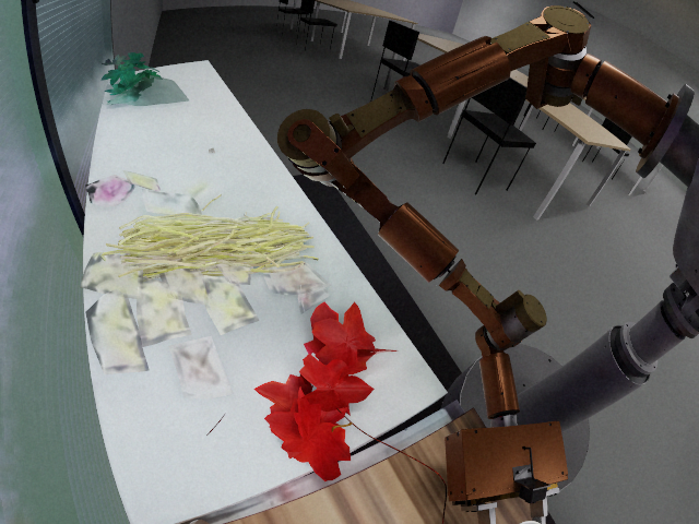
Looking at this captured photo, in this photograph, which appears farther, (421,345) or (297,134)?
(421,345)

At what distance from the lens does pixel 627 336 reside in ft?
1.793

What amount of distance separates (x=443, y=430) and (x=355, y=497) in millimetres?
155

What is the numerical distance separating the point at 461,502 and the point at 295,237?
472 mm

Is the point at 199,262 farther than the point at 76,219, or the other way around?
the point at 76,219

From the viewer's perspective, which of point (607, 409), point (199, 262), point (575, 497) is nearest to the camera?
point (199, 262)

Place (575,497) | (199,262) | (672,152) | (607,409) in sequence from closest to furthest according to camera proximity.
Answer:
(672,152), (199,262), (575,497), (607,409)

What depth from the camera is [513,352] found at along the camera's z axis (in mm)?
1031

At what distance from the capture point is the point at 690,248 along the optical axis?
319mm

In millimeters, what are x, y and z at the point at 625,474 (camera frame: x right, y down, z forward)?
(1370, 1055, 1034)

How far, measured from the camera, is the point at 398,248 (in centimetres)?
42.7

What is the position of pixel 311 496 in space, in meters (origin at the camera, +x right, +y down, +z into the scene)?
(-0.045, 0.277, 0.331)

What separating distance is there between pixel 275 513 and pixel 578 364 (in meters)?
0.728

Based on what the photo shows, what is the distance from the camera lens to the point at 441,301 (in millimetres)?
1572

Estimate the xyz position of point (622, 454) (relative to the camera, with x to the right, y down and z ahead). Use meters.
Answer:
(1.378, 0.975, 1.110)

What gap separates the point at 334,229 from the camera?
5.771 ft

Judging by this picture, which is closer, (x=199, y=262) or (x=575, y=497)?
(x=199, y=262)

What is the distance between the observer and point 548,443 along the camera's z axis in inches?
12.88

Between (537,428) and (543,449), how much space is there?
0.094 ft

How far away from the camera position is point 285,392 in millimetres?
411

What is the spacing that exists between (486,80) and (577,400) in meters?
0.729

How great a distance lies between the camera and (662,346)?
460 millimetres

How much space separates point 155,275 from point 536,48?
0.647 metres
